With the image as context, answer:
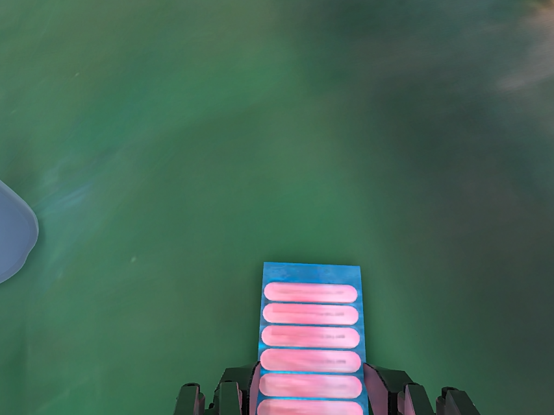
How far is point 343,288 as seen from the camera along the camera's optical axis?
237 millimetres

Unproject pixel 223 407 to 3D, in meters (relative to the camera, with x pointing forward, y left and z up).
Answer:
(0.126, 0.016, -0.059)

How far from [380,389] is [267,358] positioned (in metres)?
0.065

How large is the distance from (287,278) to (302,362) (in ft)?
0.150

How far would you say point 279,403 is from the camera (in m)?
0.210

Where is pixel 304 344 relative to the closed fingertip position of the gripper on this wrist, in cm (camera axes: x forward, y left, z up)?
(0.1, 0.4, 1.2)

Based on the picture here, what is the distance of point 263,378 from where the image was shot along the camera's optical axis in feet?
0.705

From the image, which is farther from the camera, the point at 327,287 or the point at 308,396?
the point at 327,287

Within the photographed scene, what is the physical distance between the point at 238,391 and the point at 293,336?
0.088 m

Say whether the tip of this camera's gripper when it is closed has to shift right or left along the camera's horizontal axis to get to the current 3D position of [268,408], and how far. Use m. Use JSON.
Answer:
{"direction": "left", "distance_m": 0.022}

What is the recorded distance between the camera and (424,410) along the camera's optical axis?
0.407 feet

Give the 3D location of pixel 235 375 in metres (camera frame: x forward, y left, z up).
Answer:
(0.180, 0.017, -0.070)

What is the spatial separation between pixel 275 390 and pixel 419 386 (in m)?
0.089

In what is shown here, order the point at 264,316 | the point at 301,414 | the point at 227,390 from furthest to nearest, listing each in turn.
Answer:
the point at 264,316 → the point at 301,414 → the point at 227,390

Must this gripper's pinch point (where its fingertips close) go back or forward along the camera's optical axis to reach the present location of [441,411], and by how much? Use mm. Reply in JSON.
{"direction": "back", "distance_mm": 74}

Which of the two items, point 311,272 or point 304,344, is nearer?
point 304,344

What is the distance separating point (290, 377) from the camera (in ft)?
0.705

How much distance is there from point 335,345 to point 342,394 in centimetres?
2.3

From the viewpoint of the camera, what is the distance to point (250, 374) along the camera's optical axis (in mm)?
180

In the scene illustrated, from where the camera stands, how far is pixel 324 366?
0.217m

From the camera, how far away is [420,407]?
4.97 inches

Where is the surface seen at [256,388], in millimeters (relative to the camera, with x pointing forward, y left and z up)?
(196, 9, -83)

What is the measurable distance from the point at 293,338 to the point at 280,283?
0.031 meters

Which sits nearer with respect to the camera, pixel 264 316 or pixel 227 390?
pixel 227 390

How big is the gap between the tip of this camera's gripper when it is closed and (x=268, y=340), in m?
0.026

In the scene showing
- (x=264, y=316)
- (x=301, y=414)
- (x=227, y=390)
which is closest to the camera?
(x=227, y=390)

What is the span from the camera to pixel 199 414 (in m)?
0.148
